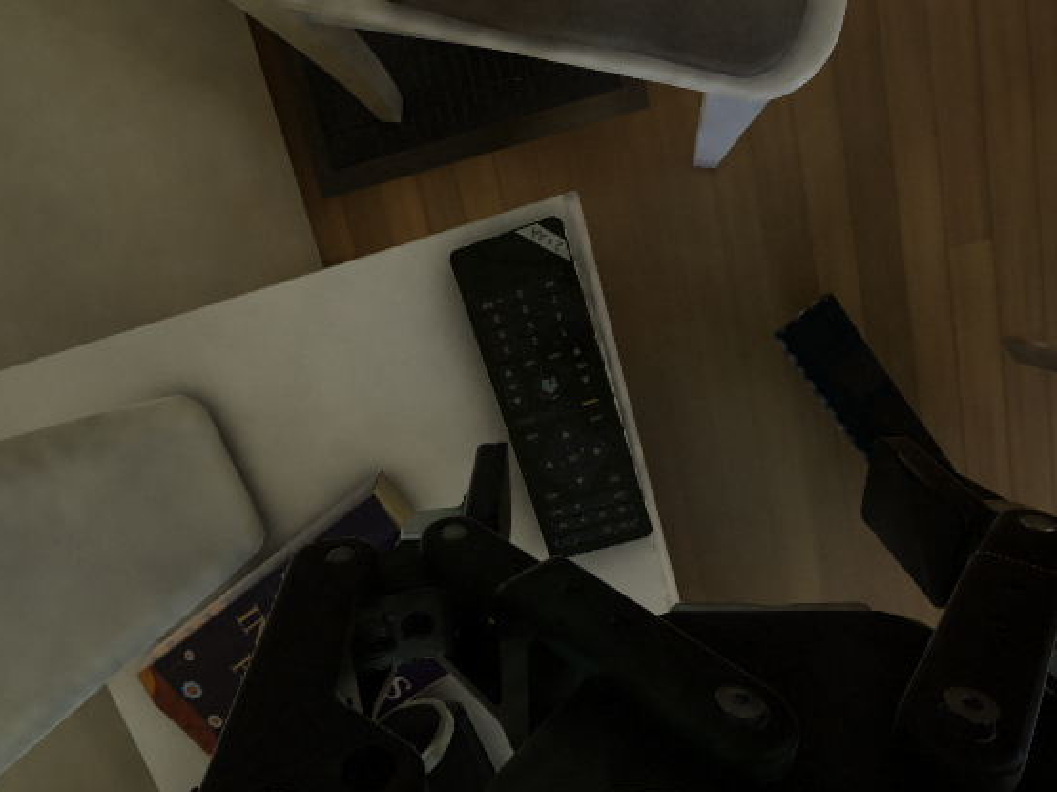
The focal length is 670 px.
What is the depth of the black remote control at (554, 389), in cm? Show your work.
Physical size ≈ 15.8 cm
Edges: (503, 232), (607, 547)
Apparent size = √((607 − 503)² + (547 − 232)²) = 332 px
Depth = focal length × physical size / apparent size = 670 × 15.8 / 332 = 31.9 cm
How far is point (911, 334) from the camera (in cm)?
91.2
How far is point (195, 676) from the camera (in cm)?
37.8
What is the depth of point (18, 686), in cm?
21.9
